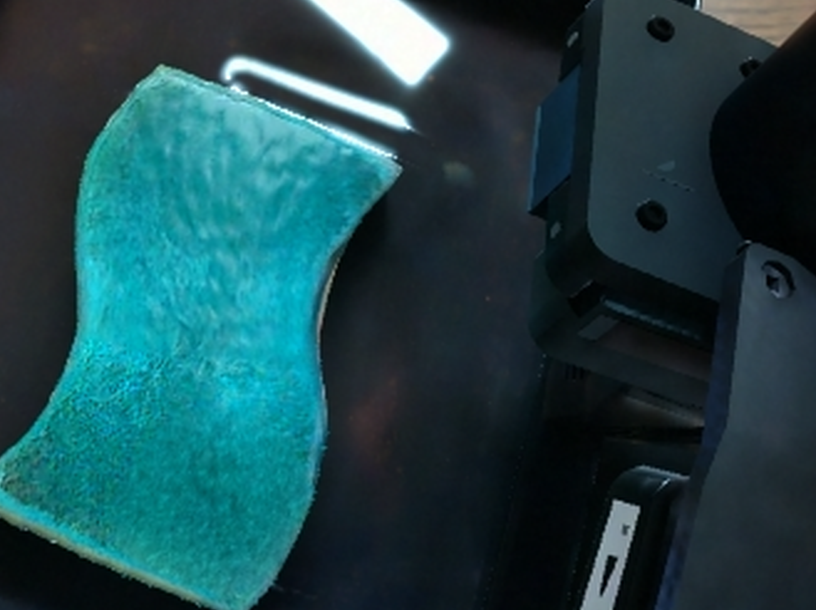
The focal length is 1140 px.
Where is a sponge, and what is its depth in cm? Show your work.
Pixel: (174, 343)
Opposite edges: (115, 569), (276, 109)
Apparent size = sqrt((276 - 115)^2 + (569 - 109)^2) = 487 px
Real size ≈ 11.4 cm
Distance from the camera = focal length * real size / apparent size = 1140 * 11.4 / 487 = 26.7 cm
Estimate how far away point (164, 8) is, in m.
0.310
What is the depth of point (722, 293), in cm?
17.9
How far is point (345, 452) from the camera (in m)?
0.286
